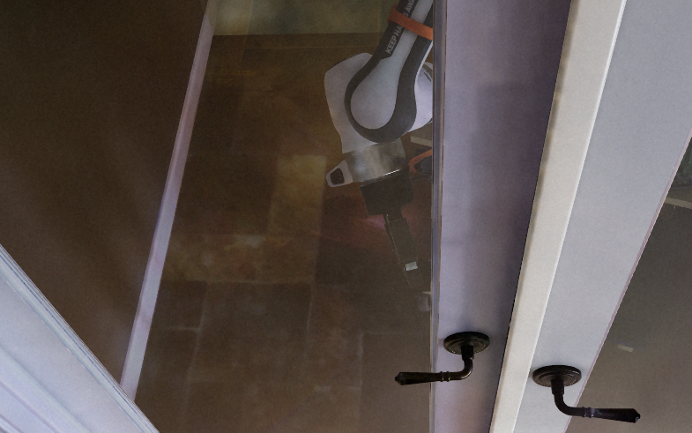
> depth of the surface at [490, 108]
74.5 centimetres.
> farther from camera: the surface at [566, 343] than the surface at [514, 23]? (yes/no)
Yes.
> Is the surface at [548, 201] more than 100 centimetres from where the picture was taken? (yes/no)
No.
